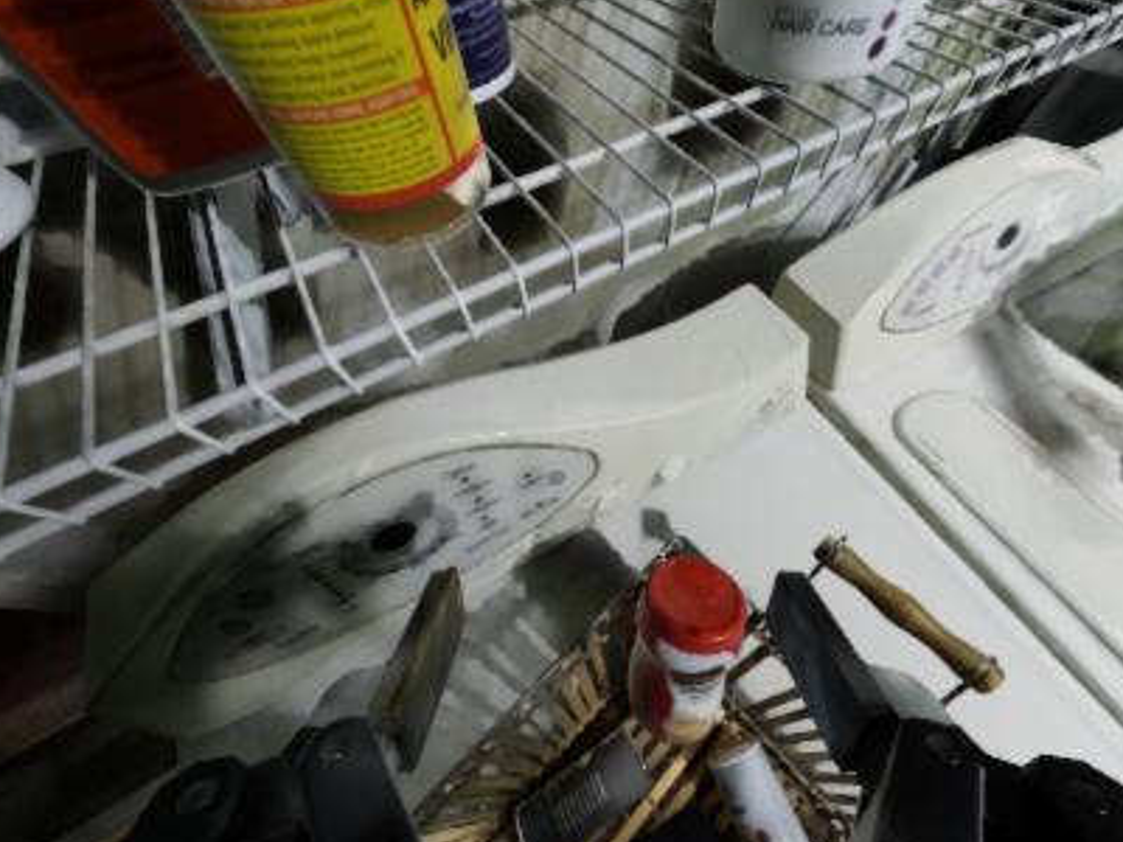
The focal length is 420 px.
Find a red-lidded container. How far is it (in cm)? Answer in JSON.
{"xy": [658, 680], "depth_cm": 27.2}
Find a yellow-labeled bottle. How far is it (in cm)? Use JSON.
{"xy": [377, 150], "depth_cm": 13.0}
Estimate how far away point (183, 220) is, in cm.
35.7
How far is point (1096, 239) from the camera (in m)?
0.540
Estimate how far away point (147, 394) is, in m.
0.450
